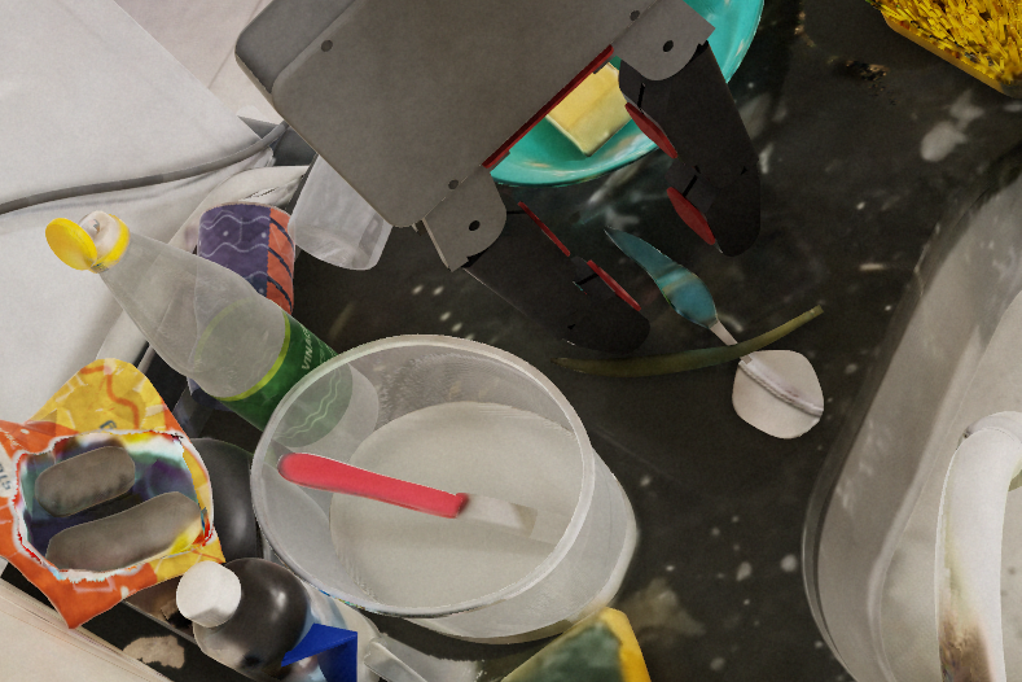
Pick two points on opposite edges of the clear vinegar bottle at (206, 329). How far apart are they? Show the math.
Actual size ~ 6.3 cm
Edge pixels: (175, 370), (245, 280)
Size in pixels = sqrt((245 - 175)**2 + (370 - 280)**2) = 114 px
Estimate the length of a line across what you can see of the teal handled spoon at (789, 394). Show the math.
Actual size ~ 4.7 cm
Edge pixels: (733, 394), (822, 394)
Size in pixels = 822 - 733 = 89 px
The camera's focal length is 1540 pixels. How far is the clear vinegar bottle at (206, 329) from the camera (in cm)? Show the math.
Distance from the camera = focal length * actual size / size in pixels = 1540 * 6.3 / 114 = 85.1 cm
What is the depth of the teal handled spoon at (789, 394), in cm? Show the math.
Distance from the camera = focal length * actual size / size in pixels = 1540 * 4.7 / 89 = 81.3 cm
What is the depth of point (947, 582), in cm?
44.5
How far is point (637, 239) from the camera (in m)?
0.883
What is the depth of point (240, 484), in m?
0.852
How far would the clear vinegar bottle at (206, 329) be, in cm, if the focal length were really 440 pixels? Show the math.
Distance from the camera = focal length * actual size / size in pixels = 440 * 6.3 / 114 = 24.3 cm
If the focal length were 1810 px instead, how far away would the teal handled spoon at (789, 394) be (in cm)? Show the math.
Distance from the camera = focal length * actual size / size in pixels = 1810 * 4.7 / 89 = 95.6 cm
